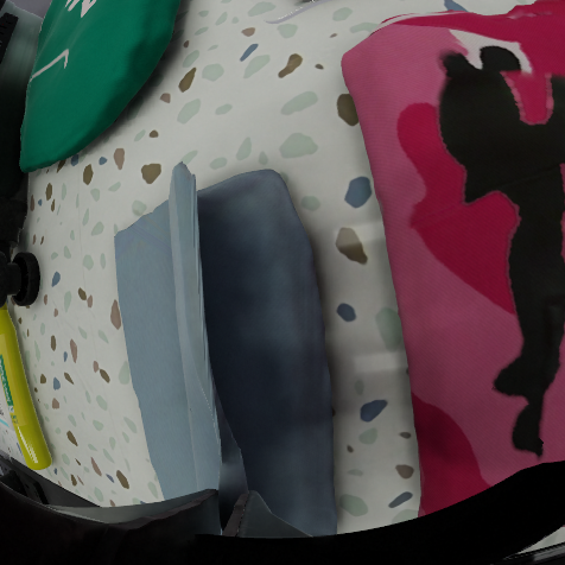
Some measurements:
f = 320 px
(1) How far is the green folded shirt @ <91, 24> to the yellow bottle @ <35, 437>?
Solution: Around 39.9 centimeters
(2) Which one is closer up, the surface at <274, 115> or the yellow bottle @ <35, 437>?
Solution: The surface at <274, 115>
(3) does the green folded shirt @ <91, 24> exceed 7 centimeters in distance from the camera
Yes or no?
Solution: Yes
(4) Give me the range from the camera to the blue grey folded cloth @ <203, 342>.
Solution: Around 9.7 centimeters
